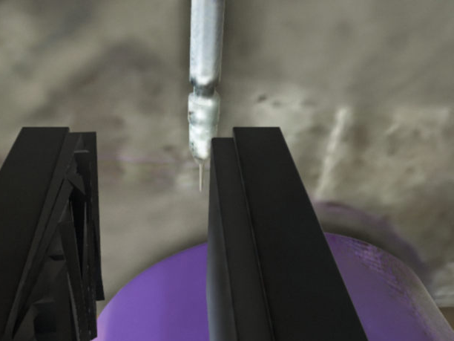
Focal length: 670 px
tool tip to the spot at (x=230, y=3):
8.0 cm
tool tip to the spot at (x=395, y=168):
12.3 cm
tool tip to the spot at (x=54, y=10):
7.8 cm
